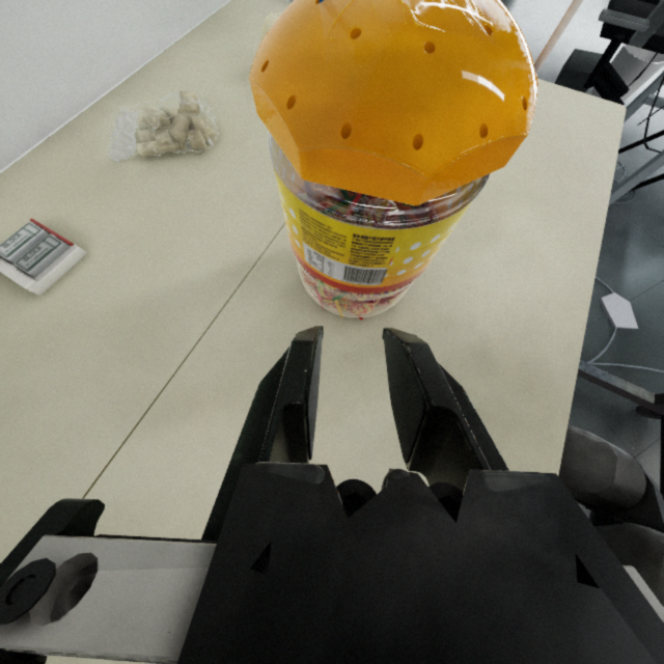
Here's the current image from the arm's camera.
Prompt: How far apart sideways are the gripper tips and point 600,241, and in what direction?
a) left: 35.7 centimeters b) right: 35.7 centimeters
Response: b)

Prompt: sideways offset point 396,276 vs gripper
a) right: 3.9 centimeters b) left: 3.9 centimeters
Response: a)

Prompt: By how much should the gripper move forward to bring its tips level with point 396,276?
a) 9.5 centimeters b) 23.9 centimeters c) 15.1 centimeters d) 6.0 centimeters
Response: a)

Prompt: left or right of the gripper, point 18,355?
a) right b) left
Response: b)

Prompt: What's the forward offset of point 600,241 from the fingertips along the tool axis?
a) 27.0 centimeters b) 106.3 centimeters c) 42.6 centimeters d) 67.3 centimeters
Response: a)

Prompt: Forward gap along the gripper's pointing direction between gripper tips and point 18,355?
a) 19.9 centimeters b) 10.8 centimeters c) 36.7 centimeters
Response: b)

